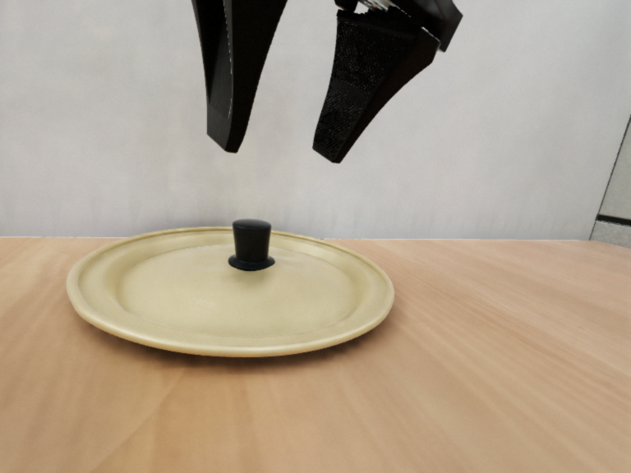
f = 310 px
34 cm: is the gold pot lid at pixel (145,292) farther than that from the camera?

Nope.

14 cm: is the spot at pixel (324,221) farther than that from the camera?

Yep.

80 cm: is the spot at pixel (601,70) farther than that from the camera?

Nope.

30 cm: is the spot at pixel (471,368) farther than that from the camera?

Nope.

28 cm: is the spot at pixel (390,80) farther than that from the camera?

Nope.

